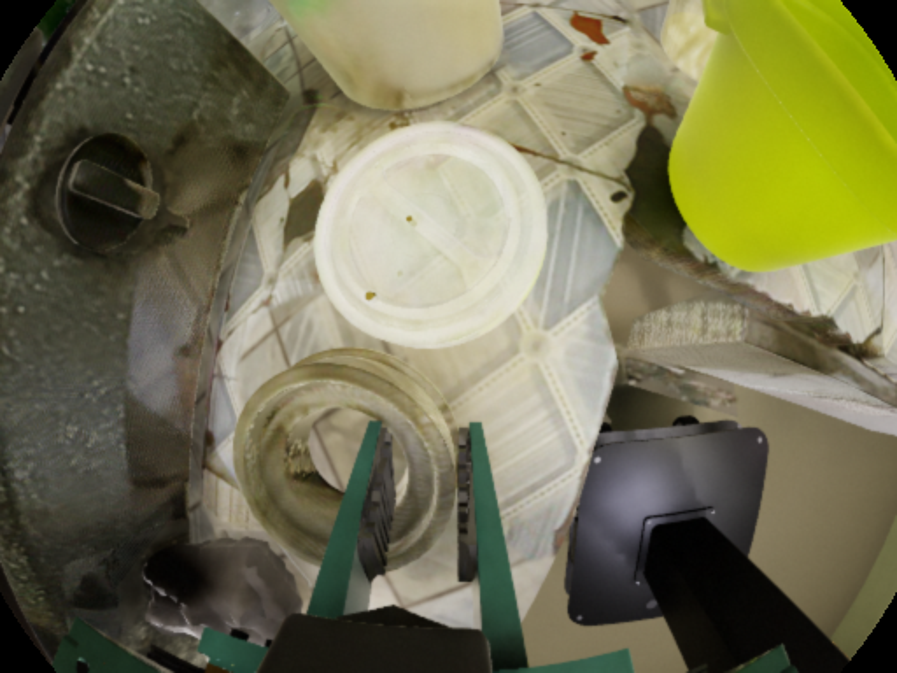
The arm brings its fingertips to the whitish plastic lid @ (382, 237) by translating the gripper 0.027 m left, 0.050 m up and 0.101 m forward.
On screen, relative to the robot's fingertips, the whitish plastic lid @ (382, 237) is higher.
